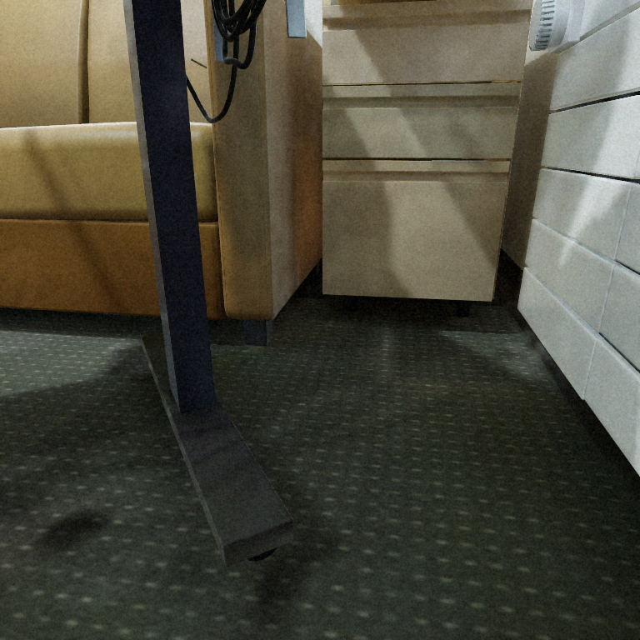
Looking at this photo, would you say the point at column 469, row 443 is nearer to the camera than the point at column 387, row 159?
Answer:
yes
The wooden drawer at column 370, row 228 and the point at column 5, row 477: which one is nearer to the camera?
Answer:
the point at column 5, row 477
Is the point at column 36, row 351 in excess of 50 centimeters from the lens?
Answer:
yes
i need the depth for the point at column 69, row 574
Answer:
50.3 centimeters
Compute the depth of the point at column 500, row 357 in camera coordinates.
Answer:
100.1 centimeters
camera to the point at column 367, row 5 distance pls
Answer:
91.0 centimeters
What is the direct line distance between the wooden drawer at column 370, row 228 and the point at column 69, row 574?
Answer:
81.4 centimeters
